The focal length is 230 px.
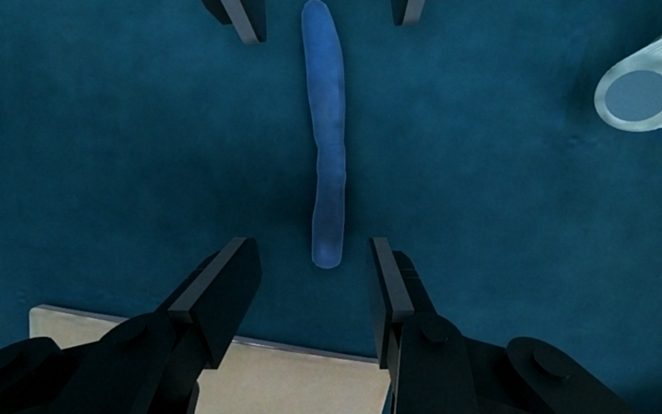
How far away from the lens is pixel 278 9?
0.115 metres

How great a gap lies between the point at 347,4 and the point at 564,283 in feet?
0.619

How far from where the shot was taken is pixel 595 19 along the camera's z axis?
0.107 meters

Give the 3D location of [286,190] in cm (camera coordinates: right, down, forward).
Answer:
(-2.3, -0.8, 12.4)

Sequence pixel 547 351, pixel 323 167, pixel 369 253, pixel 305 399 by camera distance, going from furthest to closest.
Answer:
1. pixel 305 399
2. pixel 323 167
3. pixel 369 253
4. pixel 547 351

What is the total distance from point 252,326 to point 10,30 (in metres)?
0.190

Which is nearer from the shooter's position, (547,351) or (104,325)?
(547,351)

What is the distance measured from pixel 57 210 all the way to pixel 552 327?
11.43 inches

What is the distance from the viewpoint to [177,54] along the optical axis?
0.394 ft

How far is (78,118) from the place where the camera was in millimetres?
126

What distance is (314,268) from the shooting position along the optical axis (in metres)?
0.127

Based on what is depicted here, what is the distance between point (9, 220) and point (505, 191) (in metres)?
0.273

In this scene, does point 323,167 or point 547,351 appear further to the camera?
point 323,167

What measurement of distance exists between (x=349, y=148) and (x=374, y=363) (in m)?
0.124

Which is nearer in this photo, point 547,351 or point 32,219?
point 547,351

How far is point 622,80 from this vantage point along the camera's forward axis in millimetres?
83

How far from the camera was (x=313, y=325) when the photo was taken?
0.430ft

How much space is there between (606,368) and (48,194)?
34.0 centimetres

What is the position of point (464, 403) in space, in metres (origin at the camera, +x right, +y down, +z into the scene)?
(0.021, 0.030, 0.032)

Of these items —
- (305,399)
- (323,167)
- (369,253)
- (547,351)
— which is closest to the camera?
(547,351)

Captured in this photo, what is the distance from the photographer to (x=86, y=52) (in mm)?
123

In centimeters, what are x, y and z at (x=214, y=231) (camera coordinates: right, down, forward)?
(-6.4, 1.5, 12.8)

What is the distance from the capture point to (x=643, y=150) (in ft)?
0.363
